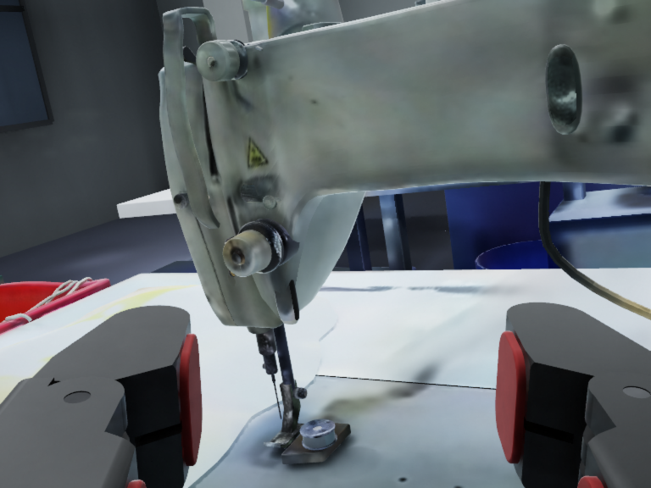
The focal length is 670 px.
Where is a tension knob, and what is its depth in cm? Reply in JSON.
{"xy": [219, 63], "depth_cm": 29.1}
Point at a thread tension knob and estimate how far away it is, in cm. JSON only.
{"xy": [249, 252], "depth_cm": 30.8}
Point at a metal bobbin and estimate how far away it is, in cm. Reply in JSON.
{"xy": [313, 440], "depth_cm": 38.0}
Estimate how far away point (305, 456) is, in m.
0.379
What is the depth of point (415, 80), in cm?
27.4
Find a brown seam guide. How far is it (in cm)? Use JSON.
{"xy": [299, 454], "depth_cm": 37.9}
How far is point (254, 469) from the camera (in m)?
0.385
